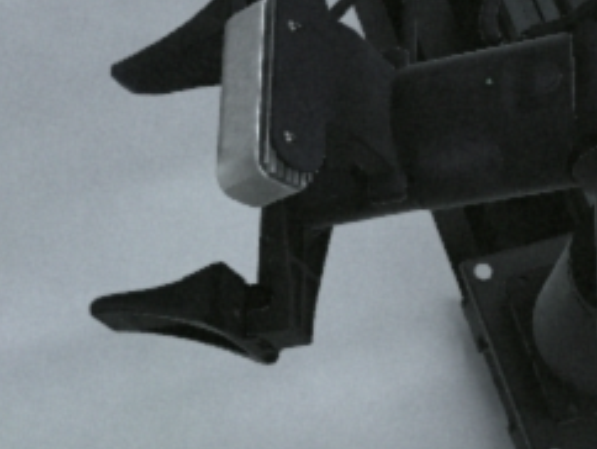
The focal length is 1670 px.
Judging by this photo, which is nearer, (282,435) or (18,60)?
(282,435)

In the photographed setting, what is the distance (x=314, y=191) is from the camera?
636 millimetres

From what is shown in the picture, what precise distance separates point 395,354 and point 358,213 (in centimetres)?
25.5

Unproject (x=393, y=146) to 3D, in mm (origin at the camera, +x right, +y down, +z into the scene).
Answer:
(35, -29, 623)

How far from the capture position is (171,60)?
0.70 metres

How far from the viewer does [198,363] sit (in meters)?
0.88

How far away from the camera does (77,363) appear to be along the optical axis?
34.30 inches

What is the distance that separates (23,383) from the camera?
2.835 feet

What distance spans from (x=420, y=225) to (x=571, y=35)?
0.32 meters

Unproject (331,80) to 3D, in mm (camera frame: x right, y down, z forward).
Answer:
(12, -52, 598)

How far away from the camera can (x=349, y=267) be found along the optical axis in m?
0.91

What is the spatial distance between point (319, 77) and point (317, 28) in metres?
0.02

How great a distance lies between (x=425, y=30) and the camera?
1.55 meters

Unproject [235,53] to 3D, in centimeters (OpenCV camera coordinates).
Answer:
(-2.2, -6.1, 59.5)

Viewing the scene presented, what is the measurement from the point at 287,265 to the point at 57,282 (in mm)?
282

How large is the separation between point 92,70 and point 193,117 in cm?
6.3

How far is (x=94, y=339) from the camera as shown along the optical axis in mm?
877

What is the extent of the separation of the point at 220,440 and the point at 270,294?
9.15 inches

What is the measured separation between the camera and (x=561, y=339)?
802 mm
